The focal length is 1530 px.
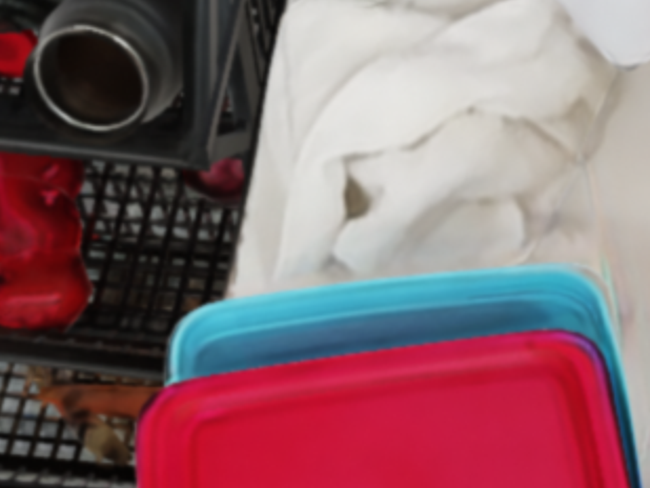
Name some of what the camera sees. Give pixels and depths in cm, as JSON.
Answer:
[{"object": "carrot", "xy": [112, 394], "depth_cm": 129.1}]

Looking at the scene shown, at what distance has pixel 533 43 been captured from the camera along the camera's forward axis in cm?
63.2

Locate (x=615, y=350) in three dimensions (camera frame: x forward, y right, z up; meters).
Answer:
(0.512, 0.098, -0.036)

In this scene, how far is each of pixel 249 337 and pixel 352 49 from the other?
0.157 m

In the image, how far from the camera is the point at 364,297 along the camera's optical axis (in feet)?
1.743

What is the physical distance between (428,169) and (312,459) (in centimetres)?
16.9

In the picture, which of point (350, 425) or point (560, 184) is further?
point (560, 184)

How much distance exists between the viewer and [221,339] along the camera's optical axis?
1.774 ft

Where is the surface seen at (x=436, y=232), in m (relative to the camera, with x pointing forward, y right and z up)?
(0.623, 0.045, 0.005)

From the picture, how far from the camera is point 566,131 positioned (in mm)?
653

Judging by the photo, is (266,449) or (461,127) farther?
(461,127)

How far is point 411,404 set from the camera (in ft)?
1.630

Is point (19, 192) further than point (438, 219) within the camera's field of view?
Yes

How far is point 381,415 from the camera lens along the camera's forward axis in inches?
19.53

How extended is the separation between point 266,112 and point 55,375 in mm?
709

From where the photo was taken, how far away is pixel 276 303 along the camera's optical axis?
0.529 metres

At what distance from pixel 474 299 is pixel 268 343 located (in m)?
0.075

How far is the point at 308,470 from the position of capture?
0.489 m
